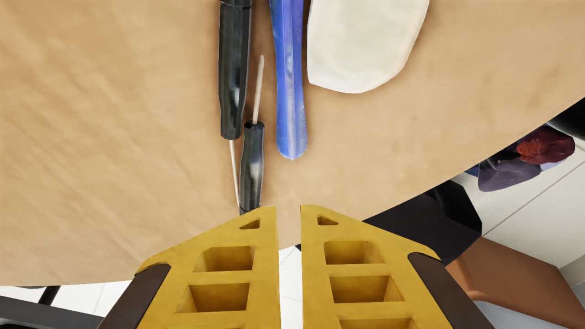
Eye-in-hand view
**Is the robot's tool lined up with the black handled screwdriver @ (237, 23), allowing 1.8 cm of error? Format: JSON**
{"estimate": false}

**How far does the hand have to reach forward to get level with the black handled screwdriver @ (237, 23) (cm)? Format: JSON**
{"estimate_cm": 3.0}

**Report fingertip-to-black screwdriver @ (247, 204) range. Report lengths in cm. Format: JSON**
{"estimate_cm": 4.6}

